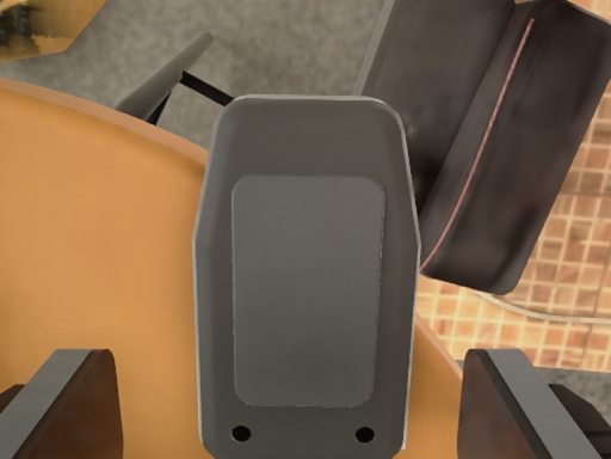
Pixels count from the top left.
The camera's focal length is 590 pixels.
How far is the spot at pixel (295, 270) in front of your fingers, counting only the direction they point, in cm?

1.6cm

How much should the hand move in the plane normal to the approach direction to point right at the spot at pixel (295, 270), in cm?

Right by 0.1cm and up by 1.7cm

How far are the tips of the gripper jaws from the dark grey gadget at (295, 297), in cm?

2.0cm

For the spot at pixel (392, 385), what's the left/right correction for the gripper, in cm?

Right by 1.7cm

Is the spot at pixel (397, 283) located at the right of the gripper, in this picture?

Yes

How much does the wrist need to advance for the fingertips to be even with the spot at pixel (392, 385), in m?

0.016m

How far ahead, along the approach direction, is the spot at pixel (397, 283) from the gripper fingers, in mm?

16mm

